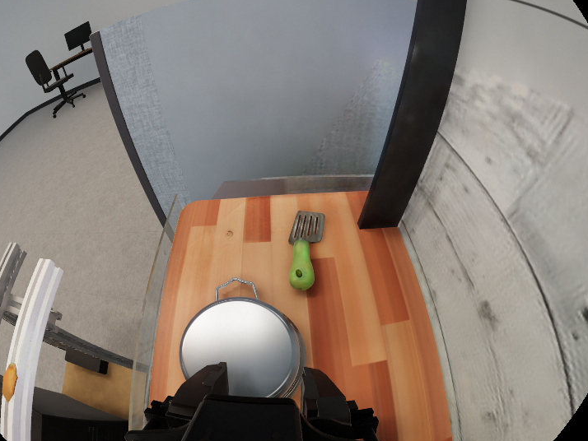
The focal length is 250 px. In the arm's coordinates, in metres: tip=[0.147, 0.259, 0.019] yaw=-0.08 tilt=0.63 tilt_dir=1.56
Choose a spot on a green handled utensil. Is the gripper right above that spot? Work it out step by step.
Green handled utensil: at (301, 271)
Spot straight below the gripper: (268, 382)
Offset right in the image: about 0.024 m
Offset up in the image: about 0.087 m
Image right, in the arm's axes = (cos(yaw), sin(yaw)) = (cos(-0.08), sin(-0.08)) = (0.997, -0.080)
Image up, in the arm's axes = (-sin(yaw), cos(yaw)) = (0.080, 0.997)
Move = offset right * image right + offset up * image up = 0.024 * (0.997, -0.080) + 0.087 * (0.080, 0.997) = (0.031, 0.085) m
Target = tip + move = (0.147, 0.259) + (0.031, 0.085) = (0.178, 0.344) m
Length of the move = sqrt(0.031^2 + 0.085^2) = 0.090 m
Lined up (within 0.02 m)? 0.090 >= 0.02, so no
